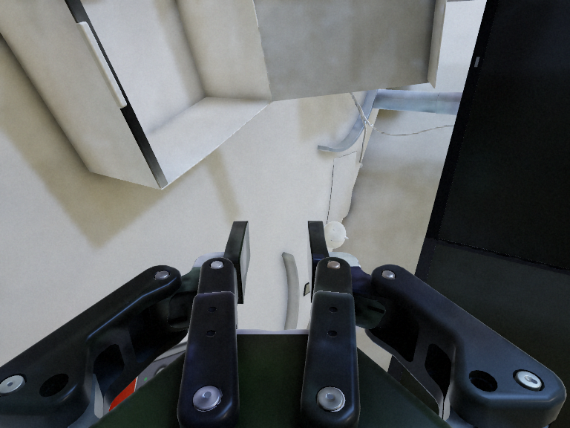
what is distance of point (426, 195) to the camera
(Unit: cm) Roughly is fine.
It's roughly 72 centimeters from the lens.
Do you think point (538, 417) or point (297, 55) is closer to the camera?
Should be point (538, 417).
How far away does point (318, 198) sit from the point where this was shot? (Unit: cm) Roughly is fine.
Approximately 61 centimeters.
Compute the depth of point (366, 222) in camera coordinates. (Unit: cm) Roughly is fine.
About 76 centimeters from the camera.
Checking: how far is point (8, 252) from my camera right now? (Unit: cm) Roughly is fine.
Somewhere near 21 centimeters.
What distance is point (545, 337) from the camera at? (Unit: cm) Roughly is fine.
Point (545, 337) sits about 42 centimeters away.
